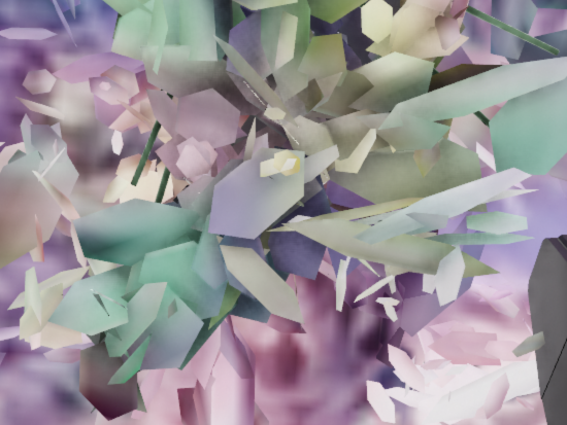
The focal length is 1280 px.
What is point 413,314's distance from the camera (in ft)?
0.87

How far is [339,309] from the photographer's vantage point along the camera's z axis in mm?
155

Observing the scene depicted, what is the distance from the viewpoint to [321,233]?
5.18 inches

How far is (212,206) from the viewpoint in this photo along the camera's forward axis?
0.420 ft

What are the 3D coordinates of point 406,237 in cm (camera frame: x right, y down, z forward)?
(1.3, 0.3, 13.8)

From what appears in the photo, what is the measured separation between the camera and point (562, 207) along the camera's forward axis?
0.26 metres

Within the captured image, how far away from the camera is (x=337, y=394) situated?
27.4cm

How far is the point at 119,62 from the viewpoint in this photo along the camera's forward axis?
238mm

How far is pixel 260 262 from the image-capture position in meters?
0.13

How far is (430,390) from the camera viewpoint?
10.37 inches
